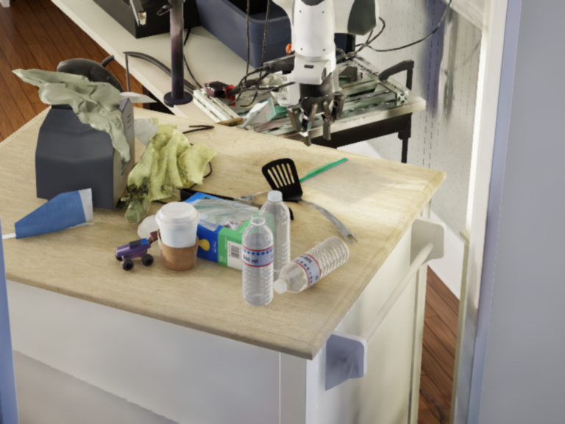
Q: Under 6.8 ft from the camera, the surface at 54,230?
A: No.
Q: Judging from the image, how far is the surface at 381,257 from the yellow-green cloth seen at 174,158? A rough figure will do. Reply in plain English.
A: Just about 2 ft.
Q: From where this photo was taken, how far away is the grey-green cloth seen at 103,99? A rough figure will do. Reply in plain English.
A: Looks like 11 ft.
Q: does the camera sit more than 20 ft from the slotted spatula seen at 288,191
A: No.
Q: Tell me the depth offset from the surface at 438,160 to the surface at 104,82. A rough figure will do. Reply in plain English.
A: Close to -4 ft.
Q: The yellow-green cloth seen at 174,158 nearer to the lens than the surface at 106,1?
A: Yes.
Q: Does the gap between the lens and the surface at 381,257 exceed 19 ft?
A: No.
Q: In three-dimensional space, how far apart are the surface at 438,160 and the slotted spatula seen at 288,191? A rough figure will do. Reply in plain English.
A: Approximately 5 ft.
